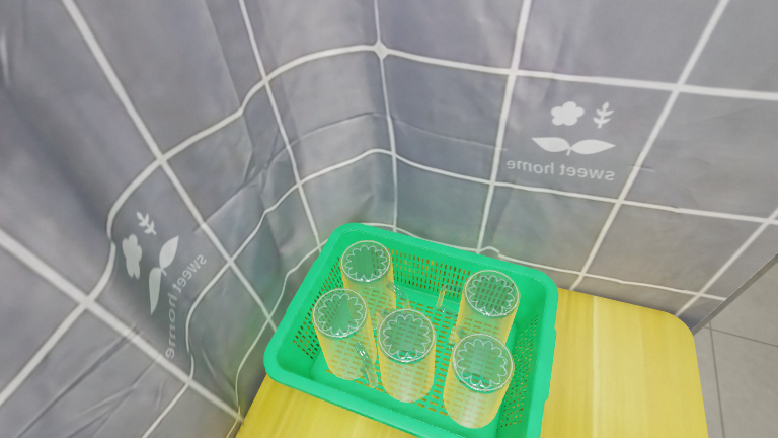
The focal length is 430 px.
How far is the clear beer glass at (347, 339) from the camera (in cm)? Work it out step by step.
Actual size ~ 7.2 cm
Edges: (320, 345), (373, 334)
Size in pixels = sqrt((373 - 320)**2 + (345 - 334)**2) = 54 px
Distance from the camera = focal length * actual size / size in pixels = 430 * 7.2 / 54 = 57.3 cm
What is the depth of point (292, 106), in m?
0.52
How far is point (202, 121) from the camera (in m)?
0.41
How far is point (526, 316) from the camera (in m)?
0.63
